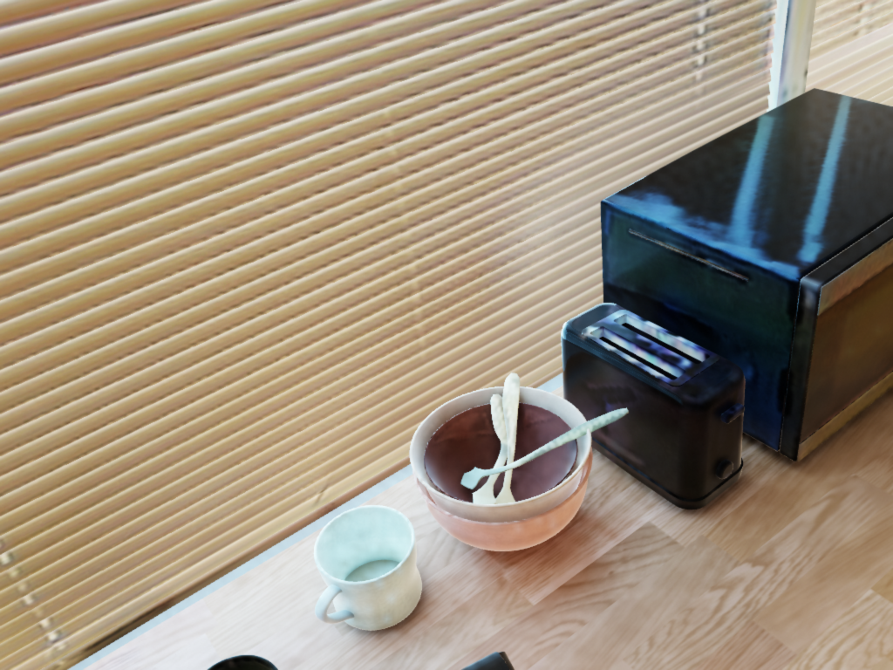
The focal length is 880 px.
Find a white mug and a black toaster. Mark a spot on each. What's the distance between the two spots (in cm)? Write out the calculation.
White mug: at (370, 549), depth ≈ 93.7 cm
Black toaster: at (602, 357), depth ≈ 95.9 cm
Difference across the image ≈ 32.4 cm
Depth difference = 95.9 − 93.7 = 2.2 cm
Total distance = √(difference across the image² + depth difference²) = √(32.4² + 2.2²) = 32.5 cm
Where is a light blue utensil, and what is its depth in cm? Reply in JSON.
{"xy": [472, 480], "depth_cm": 96.0}
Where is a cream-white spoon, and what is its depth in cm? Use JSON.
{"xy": [508, 402], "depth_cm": 98.7}
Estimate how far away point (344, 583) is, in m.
0.833
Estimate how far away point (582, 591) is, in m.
0.889
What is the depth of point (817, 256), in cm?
88.2
